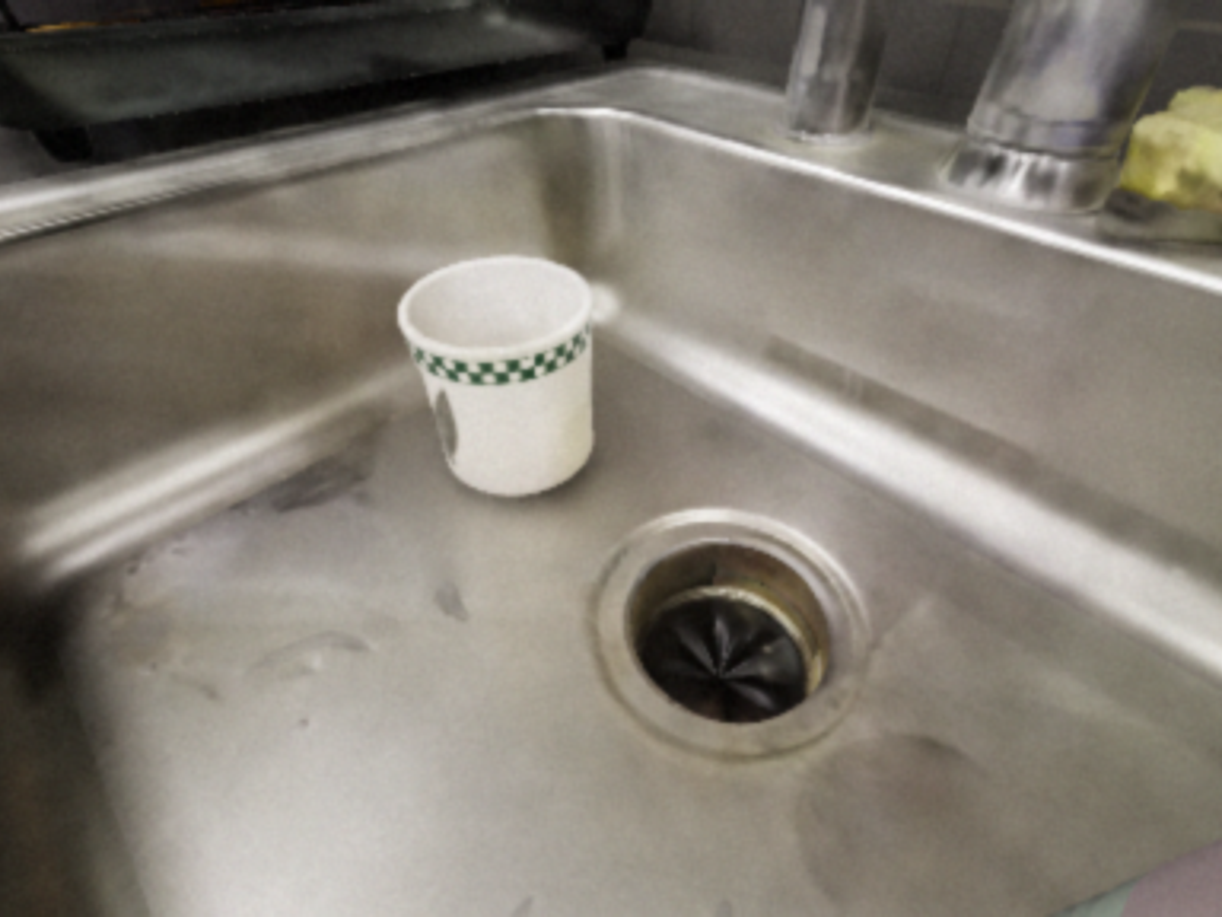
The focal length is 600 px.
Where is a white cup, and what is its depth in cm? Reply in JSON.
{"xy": [529, 437], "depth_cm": 26.3}
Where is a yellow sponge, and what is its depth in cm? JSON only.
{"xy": [1204, 167], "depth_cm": 19.1}
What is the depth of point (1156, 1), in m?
0.187
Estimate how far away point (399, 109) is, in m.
0.308
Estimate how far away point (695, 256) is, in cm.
34.2
